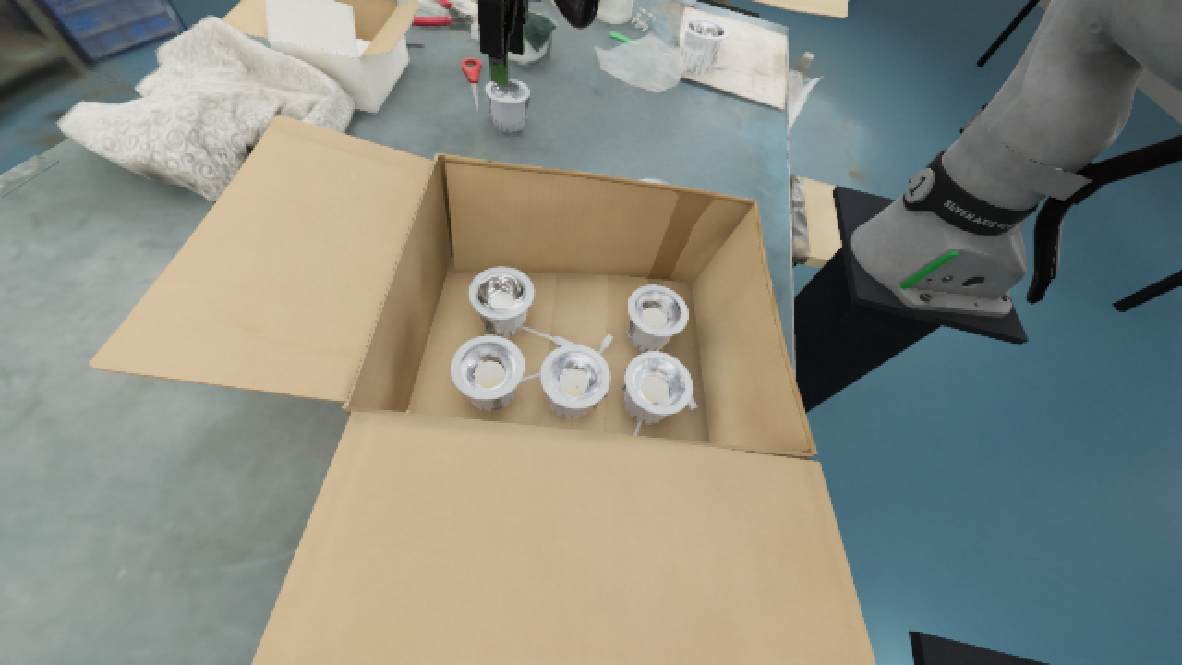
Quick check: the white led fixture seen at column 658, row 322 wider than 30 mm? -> yes
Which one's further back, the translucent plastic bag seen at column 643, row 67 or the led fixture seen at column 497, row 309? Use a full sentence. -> Of the pair the translucent plastic bag seen at column 643, row 67 and the led fixture seen at column 497, row 309, the one farther out is the translucent plastic bag.
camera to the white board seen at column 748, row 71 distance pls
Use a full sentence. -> Measured from the camera, the white board seen at column 748, row 71 is 859 mm away.
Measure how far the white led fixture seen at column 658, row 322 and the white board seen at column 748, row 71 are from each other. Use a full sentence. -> Measured point to point, the white led fixture seen at column 658, row 322 and the white board seen at column 748, row 71 are 714 mm apart.
